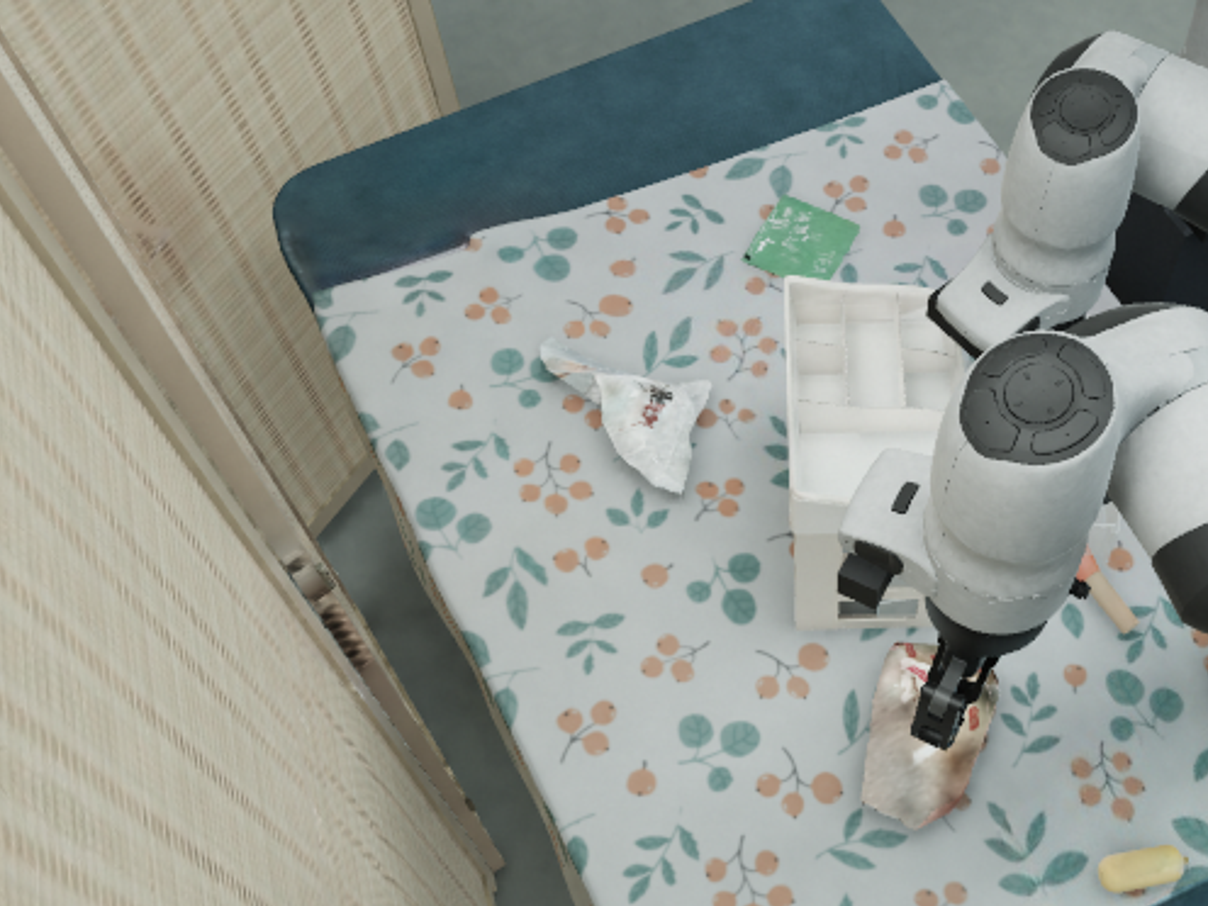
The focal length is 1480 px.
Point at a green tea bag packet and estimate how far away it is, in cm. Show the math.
Pixel: (804, 249)
Edges: (759, 226), (842, 259)
Apparent span = √((842 - 759)² + (259 - 226)²) = 89 px
Actual span ≈ 9.3 cm
Distance from the camera = focal length × actual span / apparent span = 1480 × 9.3 / 89 = 154.7 cm
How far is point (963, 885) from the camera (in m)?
1.216
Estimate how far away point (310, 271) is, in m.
1.505
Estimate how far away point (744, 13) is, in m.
1.681
